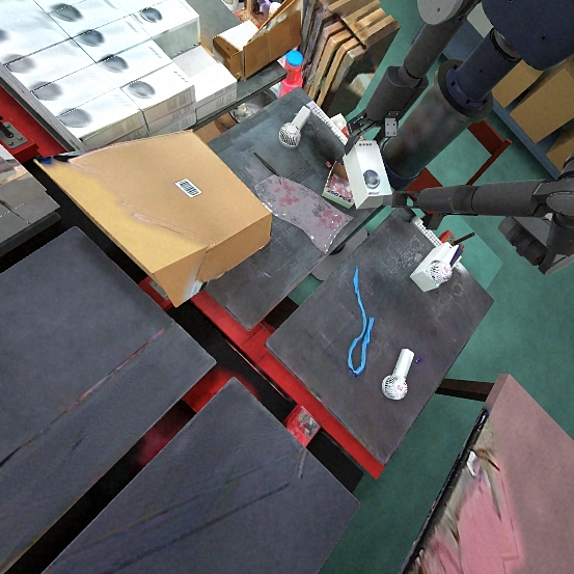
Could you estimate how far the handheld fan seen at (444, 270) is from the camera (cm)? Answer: About 75.2 cm from the camera.
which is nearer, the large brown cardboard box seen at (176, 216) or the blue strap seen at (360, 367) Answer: I'd say the large brown cardboard box.
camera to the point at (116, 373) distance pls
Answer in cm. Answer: The point at (116, 373) sits about 61.3 cm away.
